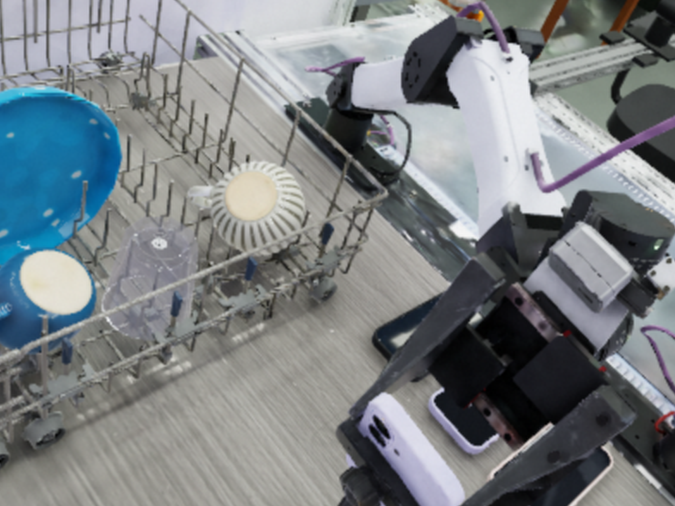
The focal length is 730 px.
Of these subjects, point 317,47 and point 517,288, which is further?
point 317,47

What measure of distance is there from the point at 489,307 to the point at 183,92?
0.54 meters

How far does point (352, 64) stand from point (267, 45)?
0.33 meters

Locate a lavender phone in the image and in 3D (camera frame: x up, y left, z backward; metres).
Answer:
(426, 486), at (-0.133, -0.051, -0.418)

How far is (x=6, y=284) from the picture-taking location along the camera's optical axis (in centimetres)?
60.3

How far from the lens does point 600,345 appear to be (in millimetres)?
425

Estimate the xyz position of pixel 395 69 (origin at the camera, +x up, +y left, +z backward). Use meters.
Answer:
(0.209, -0.066, -0.823)

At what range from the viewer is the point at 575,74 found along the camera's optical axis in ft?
4.61

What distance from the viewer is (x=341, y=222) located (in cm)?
96.1

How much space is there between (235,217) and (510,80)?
0.31 metres

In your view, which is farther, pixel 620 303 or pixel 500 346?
pixel 500 346

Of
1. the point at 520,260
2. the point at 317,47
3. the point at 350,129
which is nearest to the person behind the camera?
the point at 520,260

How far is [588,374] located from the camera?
0.41 m

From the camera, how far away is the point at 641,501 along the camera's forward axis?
77.9cm

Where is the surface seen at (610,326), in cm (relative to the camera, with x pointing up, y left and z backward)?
(-4.2, -15.8, -41.8)

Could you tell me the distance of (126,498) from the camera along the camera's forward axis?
634mm

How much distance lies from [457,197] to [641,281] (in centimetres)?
68.7

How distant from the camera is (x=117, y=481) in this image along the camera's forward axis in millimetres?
643
